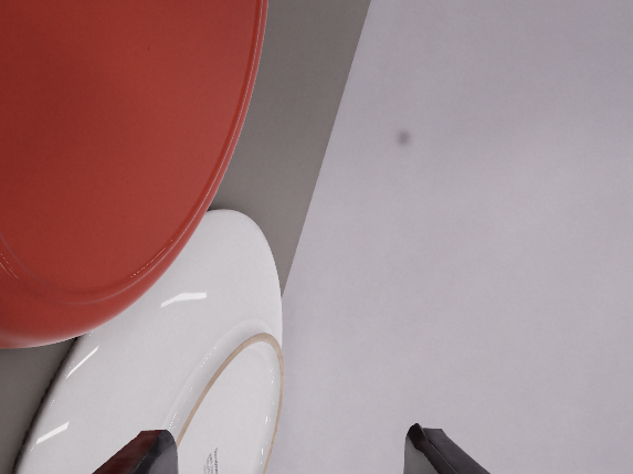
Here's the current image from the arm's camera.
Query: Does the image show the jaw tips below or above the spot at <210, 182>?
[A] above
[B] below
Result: B
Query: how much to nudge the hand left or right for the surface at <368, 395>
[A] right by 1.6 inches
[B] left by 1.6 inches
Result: A
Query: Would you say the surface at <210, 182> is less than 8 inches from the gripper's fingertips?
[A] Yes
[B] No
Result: A
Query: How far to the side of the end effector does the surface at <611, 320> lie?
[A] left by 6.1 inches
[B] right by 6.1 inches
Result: B
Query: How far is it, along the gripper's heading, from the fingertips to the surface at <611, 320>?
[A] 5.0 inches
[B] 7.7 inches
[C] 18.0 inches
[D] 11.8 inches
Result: B
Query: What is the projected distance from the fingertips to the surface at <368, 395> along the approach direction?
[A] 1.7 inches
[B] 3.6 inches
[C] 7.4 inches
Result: C
